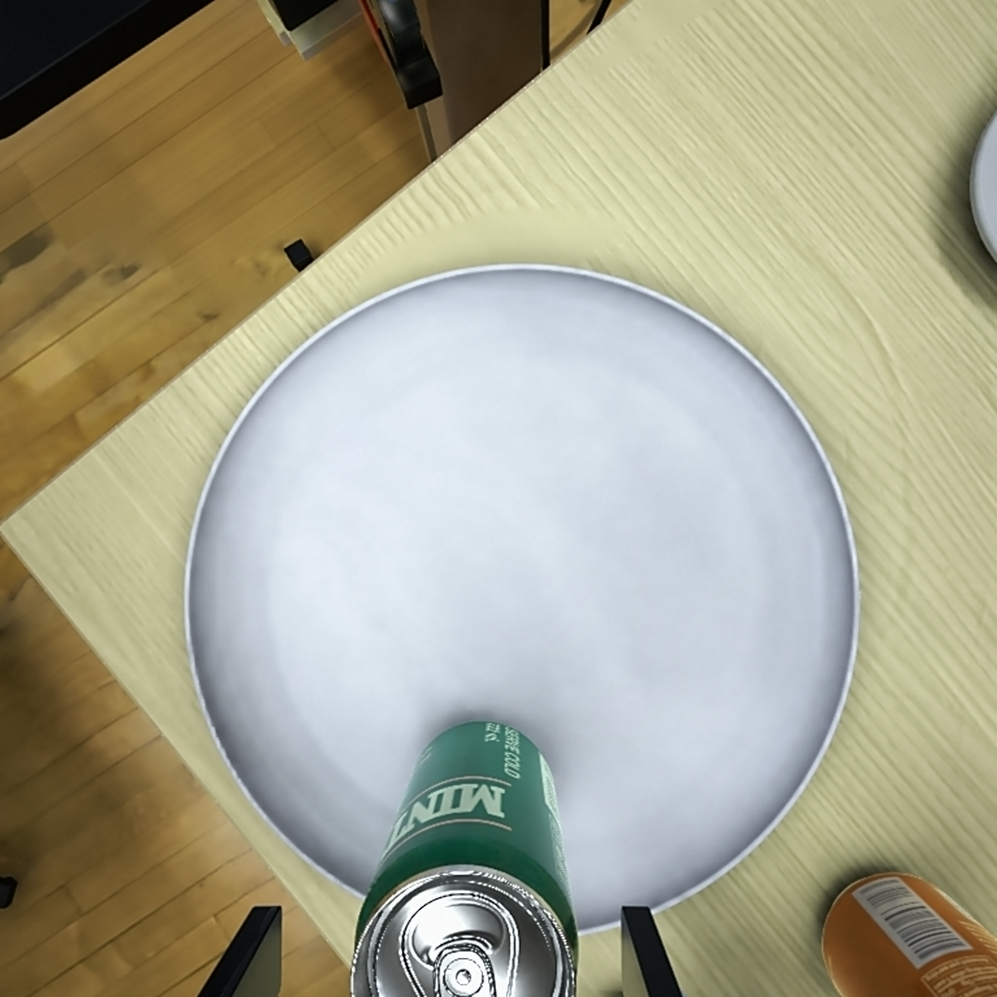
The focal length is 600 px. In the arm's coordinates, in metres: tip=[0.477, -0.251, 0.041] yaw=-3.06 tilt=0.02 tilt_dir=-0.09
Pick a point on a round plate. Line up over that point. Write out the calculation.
Round plate: pixel (688, 676)
Spot straight below the gripper: (473, 782)
Error right in the image ~ 0.088 m
Error up in the image ~ 0.039 m
Image right, in the arm's axes = (cos(yaw), sin(yaw)) = (cos(-3.06), sin(-3.06)) = (-0.997, -0.082)
Image up, in the arm's axes = (-sin(yaw), cos(yaw)) = (0.082, -0.997)
Move = error right * image right + error up * image up = 0.088 * (-0.997, -0.082) + 0.039 * (0.082, -0.997) = (-0.085, -0.046) m
Goal = tip + move = (0.477, -0.251) + (-0.085, -0.046) = (0.392, -0.297) m
Length of the move = sqrt((-0.085)**2 + (-0.046)**2) = 0.097 m
Already lined up (within 0.02 m)? 0.097 >= 0.02, so no
